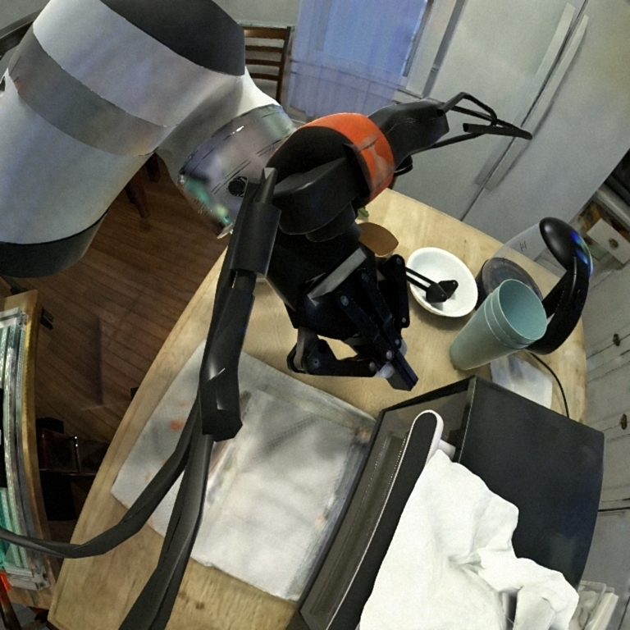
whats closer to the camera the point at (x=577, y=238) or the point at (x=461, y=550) The point at (x=461, y=550)
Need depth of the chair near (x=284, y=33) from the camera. 127.8 cm
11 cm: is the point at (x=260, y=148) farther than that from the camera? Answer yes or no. Yes
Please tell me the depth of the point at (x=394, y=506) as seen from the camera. 18.0 cm
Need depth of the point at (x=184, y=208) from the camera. 171.2 cm
